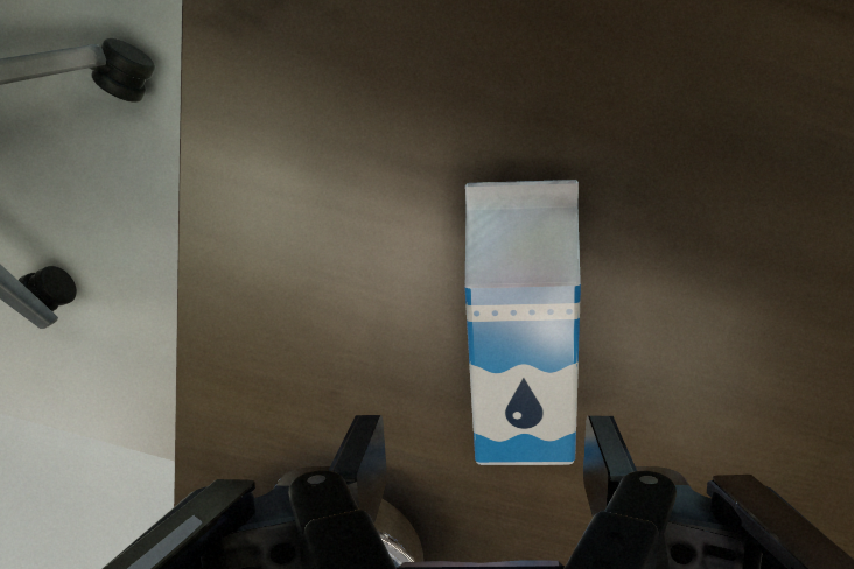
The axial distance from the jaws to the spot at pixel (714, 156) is 71 millimetres.
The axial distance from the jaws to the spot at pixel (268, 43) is 69 millimetres.
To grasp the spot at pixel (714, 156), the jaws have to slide right.
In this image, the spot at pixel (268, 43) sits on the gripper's left.
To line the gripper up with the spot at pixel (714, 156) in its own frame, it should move 81 millimetres right and 79 millimetres up.
